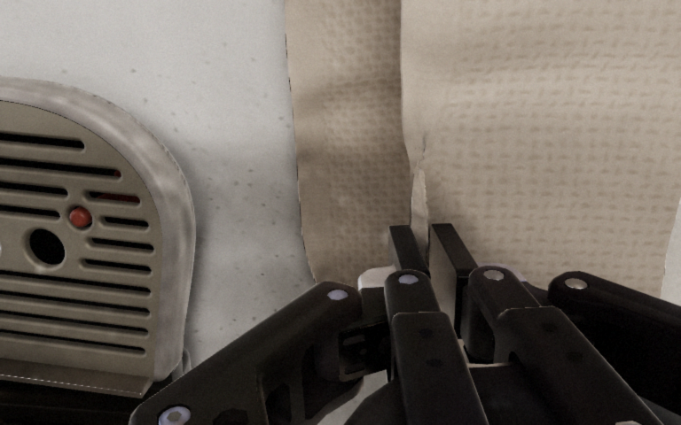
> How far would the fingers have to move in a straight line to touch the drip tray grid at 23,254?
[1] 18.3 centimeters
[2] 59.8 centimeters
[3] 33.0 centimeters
1
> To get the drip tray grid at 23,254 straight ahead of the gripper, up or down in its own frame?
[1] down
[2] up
1
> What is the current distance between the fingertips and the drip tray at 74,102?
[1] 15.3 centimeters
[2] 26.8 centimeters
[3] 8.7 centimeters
1
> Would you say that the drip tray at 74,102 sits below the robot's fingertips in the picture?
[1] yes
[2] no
2
